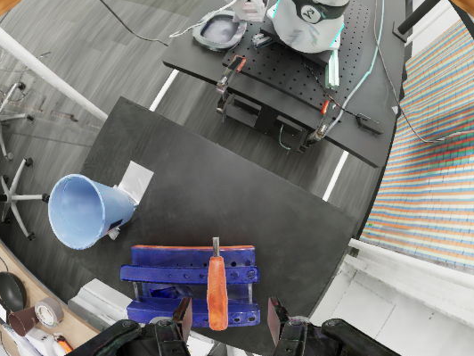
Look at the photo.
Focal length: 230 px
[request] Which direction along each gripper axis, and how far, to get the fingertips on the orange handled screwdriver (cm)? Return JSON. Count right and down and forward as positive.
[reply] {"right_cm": -1.0, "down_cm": -0.5, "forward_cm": 4.4}
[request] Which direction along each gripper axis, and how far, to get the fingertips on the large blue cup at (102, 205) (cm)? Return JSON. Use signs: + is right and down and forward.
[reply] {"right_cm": -14.2, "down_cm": -6.7, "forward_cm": 8.1}
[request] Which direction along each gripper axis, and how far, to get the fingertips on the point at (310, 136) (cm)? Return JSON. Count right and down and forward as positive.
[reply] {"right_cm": 18.5, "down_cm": -21.0, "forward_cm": 33.5}
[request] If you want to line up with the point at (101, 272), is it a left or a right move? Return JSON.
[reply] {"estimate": "left"}
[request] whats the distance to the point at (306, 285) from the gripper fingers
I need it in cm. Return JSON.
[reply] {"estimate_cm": 27.6}
